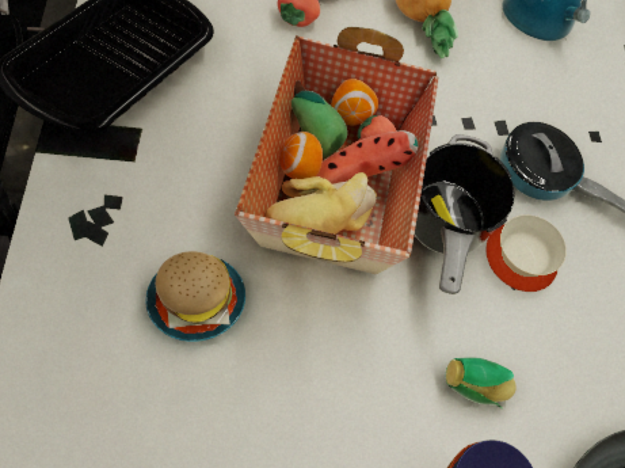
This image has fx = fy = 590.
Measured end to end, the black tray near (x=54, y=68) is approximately 253 mm.
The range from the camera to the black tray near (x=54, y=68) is 723 mm.
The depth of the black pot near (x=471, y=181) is 745 mm.
